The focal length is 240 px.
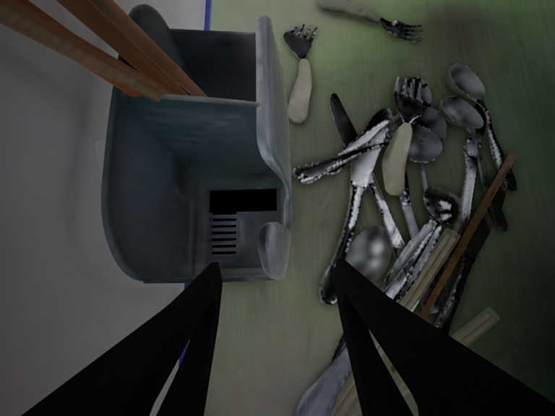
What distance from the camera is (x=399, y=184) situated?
0.245 m

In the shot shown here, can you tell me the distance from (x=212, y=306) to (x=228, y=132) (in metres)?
0.095

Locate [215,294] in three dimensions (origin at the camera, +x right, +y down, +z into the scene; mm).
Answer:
(-25, 36, 100)

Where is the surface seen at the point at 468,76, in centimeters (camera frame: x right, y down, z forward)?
(22.7, -15.7, 28.8)

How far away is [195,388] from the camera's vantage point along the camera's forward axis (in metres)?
0.081

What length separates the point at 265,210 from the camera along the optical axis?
0.793ft

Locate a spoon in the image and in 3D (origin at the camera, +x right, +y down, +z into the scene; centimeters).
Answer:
(457, 79), at (21.8, -15.7, 29.4)

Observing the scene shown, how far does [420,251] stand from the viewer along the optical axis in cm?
23.2

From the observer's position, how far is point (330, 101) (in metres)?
0.286

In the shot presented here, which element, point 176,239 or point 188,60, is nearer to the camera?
point 176,239

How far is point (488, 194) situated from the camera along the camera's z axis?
249 mm

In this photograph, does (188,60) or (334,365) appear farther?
(334,365)

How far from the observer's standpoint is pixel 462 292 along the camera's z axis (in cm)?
23.4

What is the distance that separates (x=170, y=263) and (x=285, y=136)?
0.110 metres

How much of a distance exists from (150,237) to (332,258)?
169 mm

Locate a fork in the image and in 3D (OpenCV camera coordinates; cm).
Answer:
[304, 92], at (3.1, -13.4, 28.1)

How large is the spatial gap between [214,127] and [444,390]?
0.138 metres

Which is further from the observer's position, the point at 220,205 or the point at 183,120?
the point at 220,205

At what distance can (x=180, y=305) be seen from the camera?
73 millimetres
